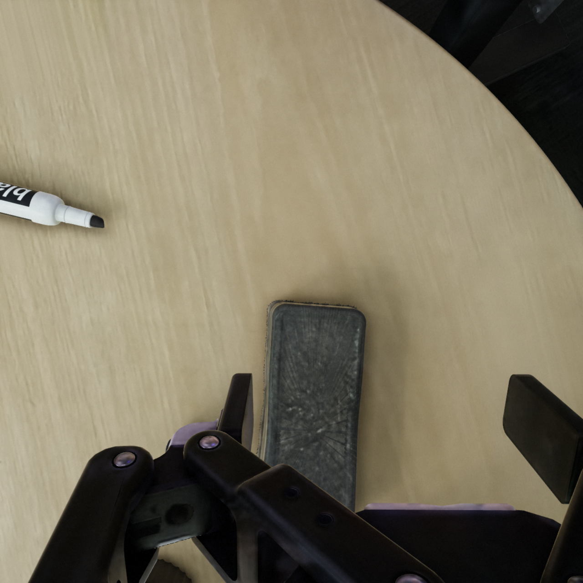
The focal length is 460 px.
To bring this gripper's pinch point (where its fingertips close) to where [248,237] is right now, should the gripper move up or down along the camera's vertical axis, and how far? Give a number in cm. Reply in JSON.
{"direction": "up", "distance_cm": 6.3}

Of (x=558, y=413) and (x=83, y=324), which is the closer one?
(x=558, y=413)

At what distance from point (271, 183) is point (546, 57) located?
86.4 cm

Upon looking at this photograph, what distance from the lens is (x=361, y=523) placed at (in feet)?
0.26

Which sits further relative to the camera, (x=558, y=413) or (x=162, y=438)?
(x=162, y=438)

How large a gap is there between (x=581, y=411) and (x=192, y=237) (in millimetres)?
243

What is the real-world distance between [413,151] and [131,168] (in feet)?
0.52

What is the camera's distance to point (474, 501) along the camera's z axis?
26.3 centimetres

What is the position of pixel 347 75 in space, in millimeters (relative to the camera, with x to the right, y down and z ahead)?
(32, -123, 262)

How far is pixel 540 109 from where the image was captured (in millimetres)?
946

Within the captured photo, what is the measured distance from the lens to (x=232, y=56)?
0.26 metres

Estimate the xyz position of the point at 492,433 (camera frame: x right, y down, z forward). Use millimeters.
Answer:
(115, 81, 263)

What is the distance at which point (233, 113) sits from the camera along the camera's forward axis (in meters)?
0.26

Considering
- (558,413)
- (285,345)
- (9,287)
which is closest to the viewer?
(558,413)

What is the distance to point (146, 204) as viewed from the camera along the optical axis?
0.26m

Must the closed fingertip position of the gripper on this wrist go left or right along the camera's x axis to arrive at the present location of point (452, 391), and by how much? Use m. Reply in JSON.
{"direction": "right", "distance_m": 0.062}

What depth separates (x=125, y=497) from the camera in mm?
92

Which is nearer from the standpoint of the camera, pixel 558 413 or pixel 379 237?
pixel 558 413

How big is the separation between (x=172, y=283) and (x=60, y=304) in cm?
6.3

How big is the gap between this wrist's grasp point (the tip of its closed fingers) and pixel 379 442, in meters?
0.11

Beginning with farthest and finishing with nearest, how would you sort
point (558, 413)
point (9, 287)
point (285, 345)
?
point (9, 287) > point (285, 345) > point (558, 413)

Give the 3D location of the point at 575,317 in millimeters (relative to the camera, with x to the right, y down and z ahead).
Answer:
(163, 15, 266)

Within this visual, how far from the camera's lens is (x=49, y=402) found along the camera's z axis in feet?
0.84

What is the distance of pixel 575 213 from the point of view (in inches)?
10.47

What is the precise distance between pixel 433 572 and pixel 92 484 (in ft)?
0.22

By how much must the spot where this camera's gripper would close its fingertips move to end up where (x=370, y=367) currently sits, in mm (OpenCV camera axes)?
(15, 10, 92)

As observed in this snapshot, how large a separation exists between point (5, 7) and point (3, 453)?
24.7 cm
